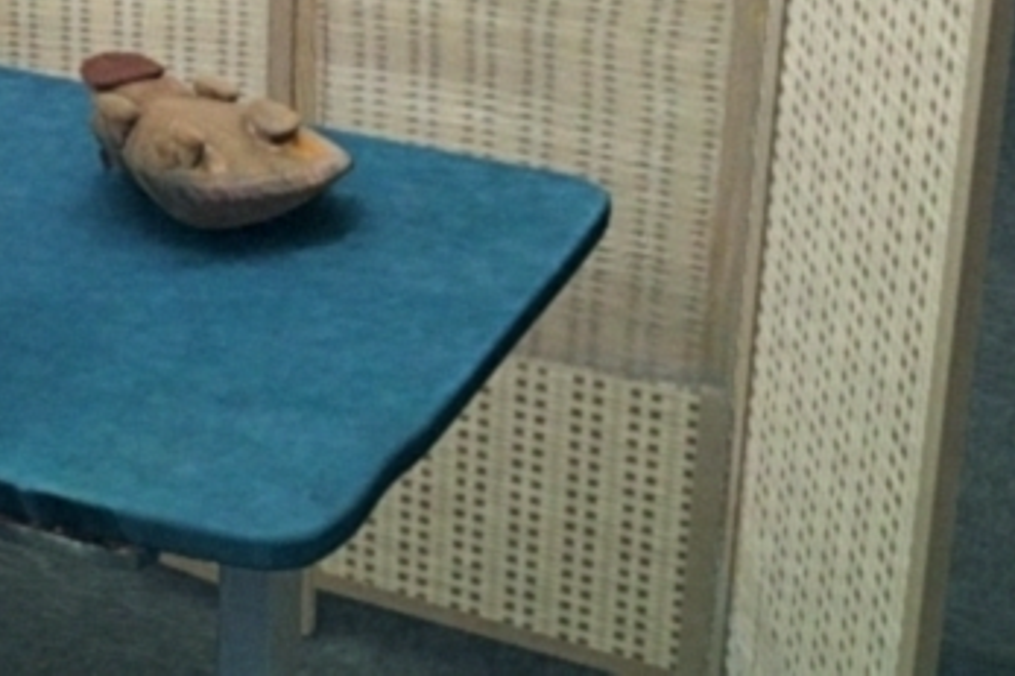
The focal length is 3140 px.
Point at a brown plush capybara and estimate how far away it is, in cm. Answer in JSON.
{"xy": [261, 174], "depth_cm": 265.3}
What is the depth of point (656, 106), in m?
3.07
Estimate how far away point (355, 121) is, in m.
3.23
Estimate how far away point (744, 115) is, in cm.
302.6
